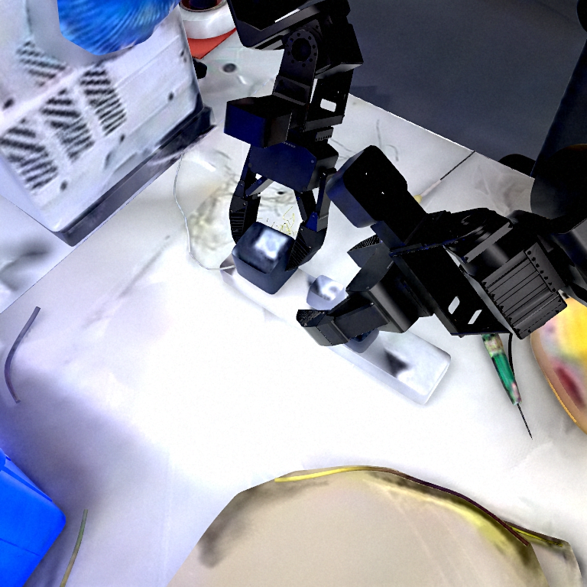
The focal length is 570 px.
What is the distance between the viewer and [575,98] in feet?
2.593

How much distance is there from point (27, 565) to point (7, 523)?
8.6 cm

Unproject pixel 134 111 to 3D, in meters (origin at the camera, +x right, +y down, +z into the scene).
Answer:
(-0.207, -0.237, 0.743)

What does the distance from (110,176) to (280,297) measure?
0.298m

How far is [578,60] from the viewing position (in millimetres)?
766

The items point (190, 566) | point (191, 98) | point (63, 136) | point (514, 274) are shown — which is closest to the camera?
point (514, 274)

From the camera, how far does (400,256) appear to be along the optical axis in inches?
17.90

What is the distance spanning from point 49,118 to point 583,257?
57.2cm

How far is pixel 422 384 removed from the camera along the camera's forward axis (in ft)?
1.992

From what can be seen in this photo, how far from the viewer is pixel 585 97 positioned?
778mm

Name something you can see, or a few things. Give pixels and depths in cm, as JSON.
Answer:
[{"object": "dark rounded cube", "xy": [269, 252], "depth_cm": 65.1}, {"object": "green handled awl", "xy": [496, 358], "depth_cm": 63.6}]

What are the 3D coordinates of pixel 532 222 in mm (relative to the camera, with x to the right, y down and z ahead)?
(161, -48, 382)

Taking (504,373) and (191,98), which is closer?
(504,373)

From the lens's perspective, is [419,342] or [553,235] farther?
[419,342]

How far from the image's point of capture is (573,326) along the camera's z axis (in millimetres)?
643

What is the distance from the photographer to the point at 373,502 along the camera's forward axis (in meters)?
0.512

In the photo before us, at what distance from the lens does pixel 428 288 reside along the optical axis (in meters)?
0.467

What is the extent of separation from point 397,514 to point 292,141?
1.240 feet
